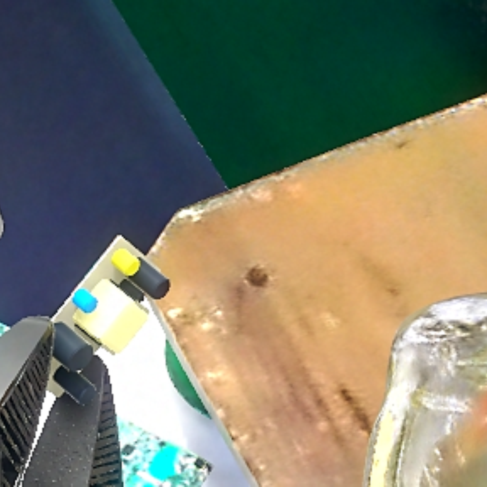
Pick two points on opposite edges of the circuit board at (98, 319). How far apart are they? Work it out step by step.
True size ≈ 5.9 cm
Endpoints: (49, 391), (144, 255)
Size in the image = √((144 - 49)² + (391 - 255)²) = 166 px
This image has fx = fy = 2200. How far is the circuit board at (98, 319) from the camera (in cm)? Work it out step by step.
Distance = focal length × true size / size in the image = 2200 × 5.9 / 166 = 78.2 cm
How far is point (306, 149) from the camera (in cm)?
112.5
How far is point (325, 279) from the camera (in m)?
0.966
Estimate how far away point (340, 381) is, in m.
0.935
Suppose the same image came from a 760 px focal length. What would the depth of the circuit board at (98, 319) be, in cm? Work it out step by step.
Distance = focal length × true size / size in the image = 760 × 5.9 / 166 = 27.0 cm
